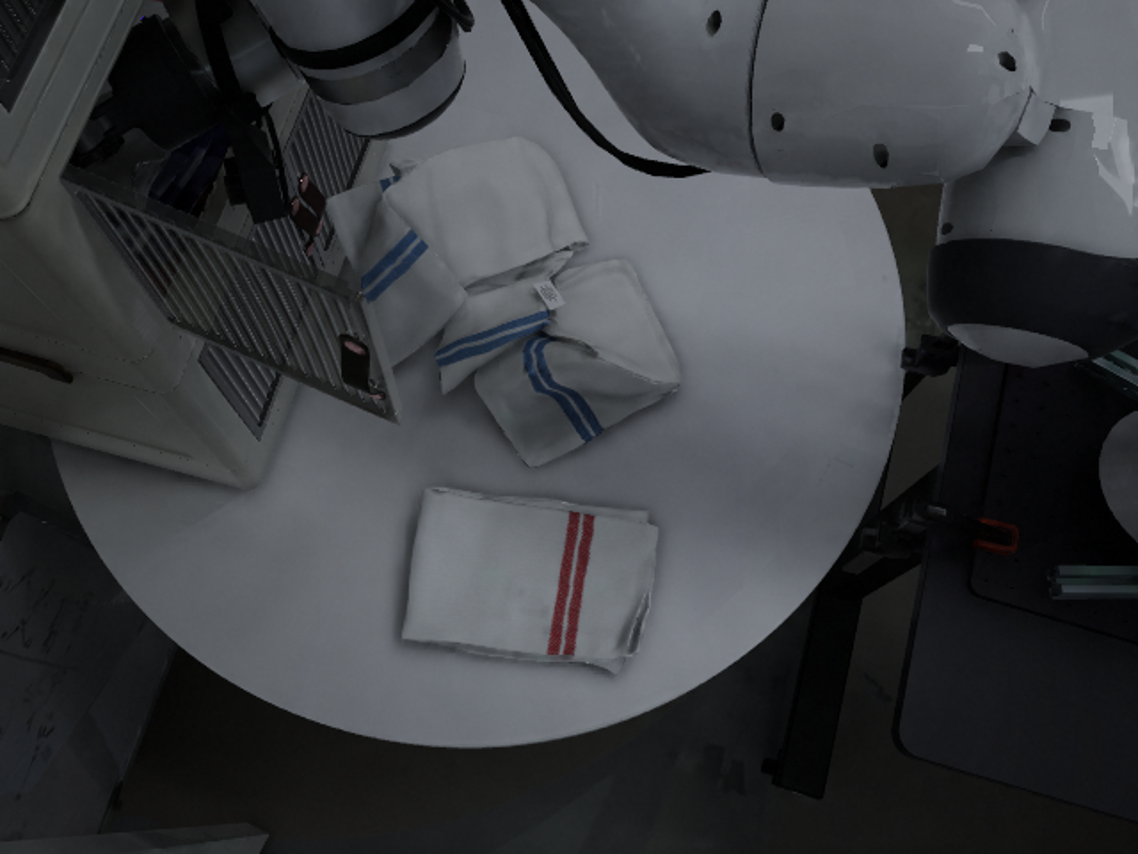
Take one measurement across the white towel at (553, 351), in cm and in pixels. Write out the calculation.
Real span ≈ 21.1 cm
Opposite edges: (475, 389), (650, 305)
Span in pixels = √((650 − 475)² + (389 − 305)²) = 194 px
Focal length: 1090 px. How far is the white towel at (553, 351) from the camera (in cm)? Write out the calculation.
Distance from the camera = focal length × real span / span in pixels = 1090 × 21.1 / 194 = 118.6 cm
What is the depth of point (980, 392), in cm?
104.3
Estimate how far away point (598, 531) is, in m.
1.066
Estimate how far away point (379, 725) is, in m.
1.015
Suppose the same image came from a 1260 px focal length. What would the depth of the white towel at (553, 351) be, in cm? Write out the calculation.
Distance from the camera = focal length × real span / span in pixels = 1260 × 21.1 / 194 = 137.0 cm
